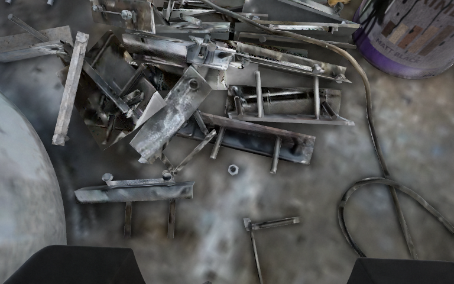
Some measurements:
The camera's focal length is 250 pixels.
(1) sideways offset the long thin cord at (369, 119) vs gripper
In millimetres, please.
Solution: right: 180
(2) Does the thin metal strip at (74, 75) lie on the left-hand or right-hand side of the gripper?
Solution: left
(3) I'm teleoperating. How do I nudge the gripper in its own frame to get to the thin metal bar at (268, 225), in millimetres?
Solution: right: 33, down: 83, forward: 162
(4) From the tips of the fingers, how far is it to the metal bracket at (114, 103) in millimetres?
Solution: 254
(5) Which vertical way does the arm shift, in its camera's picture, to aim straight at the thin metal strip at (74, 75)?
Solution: up
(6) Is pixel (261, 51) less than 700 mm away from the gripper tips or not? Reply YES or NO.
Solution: YES
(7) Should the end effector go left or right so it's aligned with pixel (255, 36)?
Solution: right
